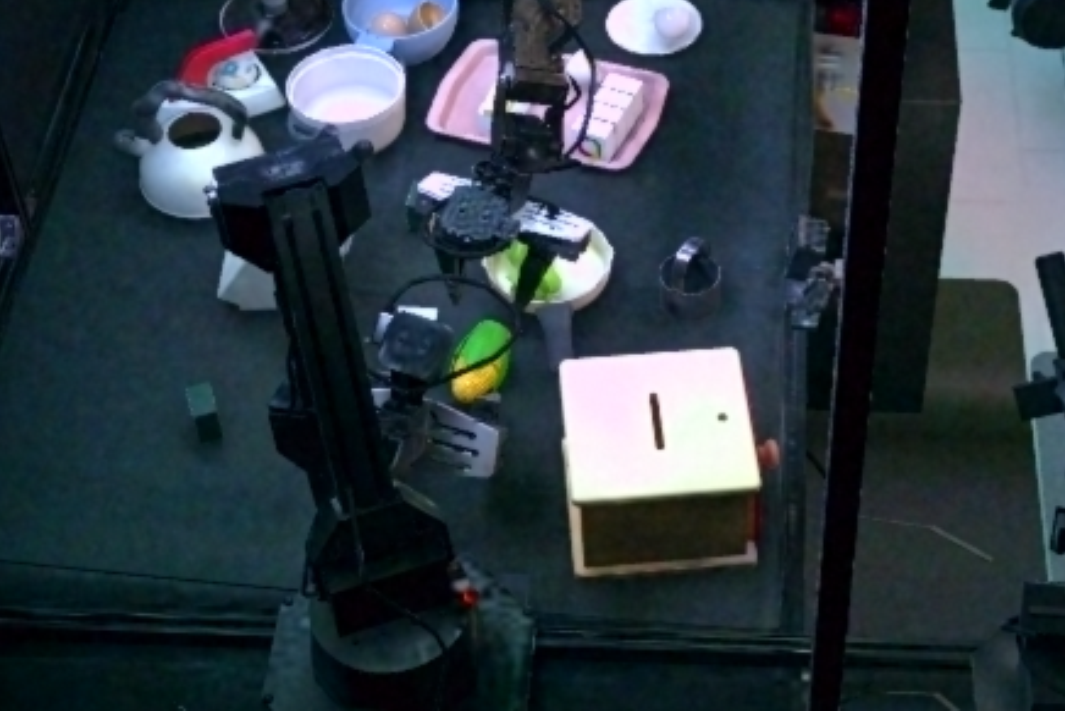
From where this photo was taken, how far away is the white kettle?
=> around 1.99 m
From where this photo was taken, how far away is the small grey biscuit cutter?
=> around 1.89 m
the small grey biscuit cutter how wide
=> around 0.06 m
